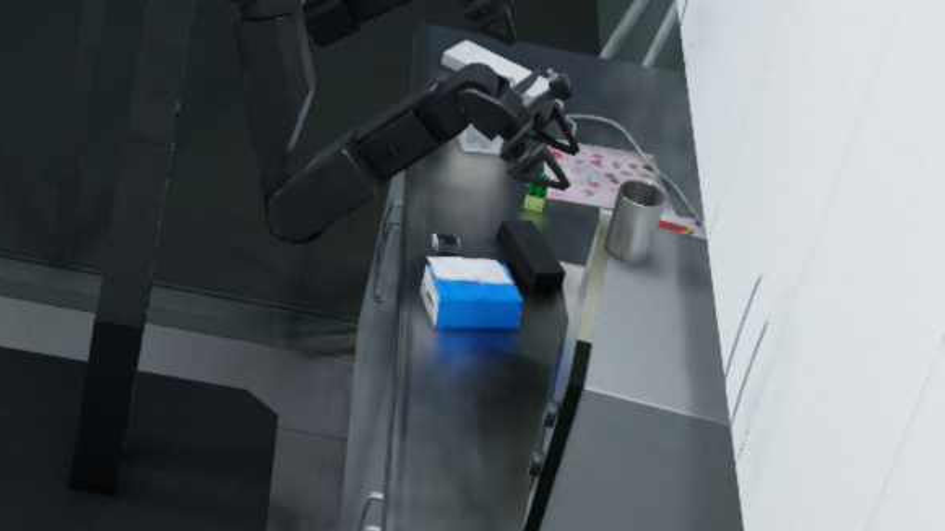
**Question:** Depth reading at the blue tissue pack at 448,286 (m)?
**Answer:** 3.78

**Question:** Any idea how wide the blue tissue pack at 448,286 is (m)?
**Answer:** 0.15

